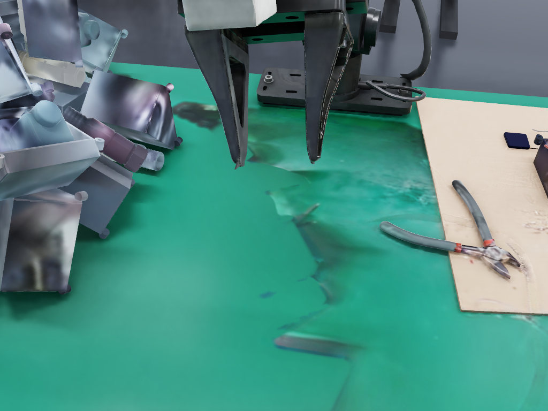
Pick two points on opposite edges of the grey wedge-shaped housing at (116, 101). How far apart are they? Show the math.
Real span ≈ 9.8 cm
Opposite edges: (86, 94), (173, 116)
Span in the image = √((173 − 86)² + (116 − 94)²) = 90 px
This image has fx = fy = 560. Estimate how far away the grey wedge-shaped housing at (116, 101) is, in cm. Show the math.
Depth = focal length × real span / span in the image = 560 × 9.8 / 90 = 61.0 cm
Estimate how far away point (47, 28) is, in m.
0.609
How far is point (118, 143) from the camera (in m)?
0.565
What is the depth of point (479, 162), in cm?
64.7
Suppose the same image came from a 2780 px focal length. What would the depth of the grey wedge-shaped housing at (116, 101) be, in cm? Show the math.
Depth = focal length × real span / span in the image = 2780 × 9.8 / 90 = 302.7 cm
